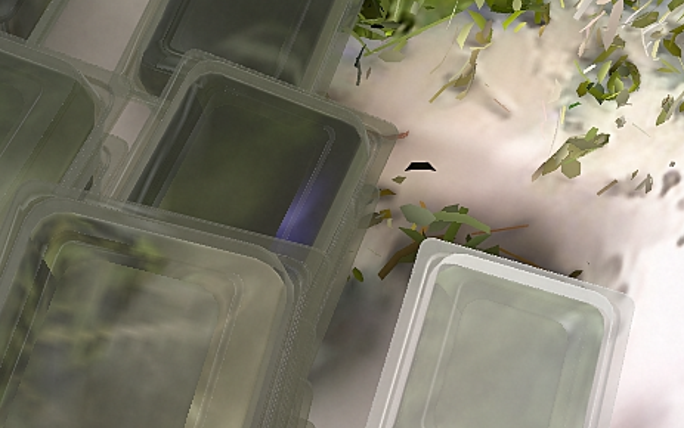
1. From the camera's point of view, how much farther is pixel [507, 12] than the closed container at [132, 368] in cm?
37.0 cm
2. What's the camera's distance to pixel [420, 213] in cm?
64.3 cm
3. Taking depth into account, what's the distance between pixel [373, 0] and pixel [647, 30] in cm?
17.3 cm
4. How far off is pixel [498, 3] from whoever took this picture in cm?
75.0 cm
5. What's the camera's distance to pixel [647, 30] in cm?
74.6 cm
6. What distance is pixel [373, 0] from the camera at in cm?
69.1 cm
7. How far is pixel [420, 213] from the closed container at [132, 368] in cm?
28.7 cm
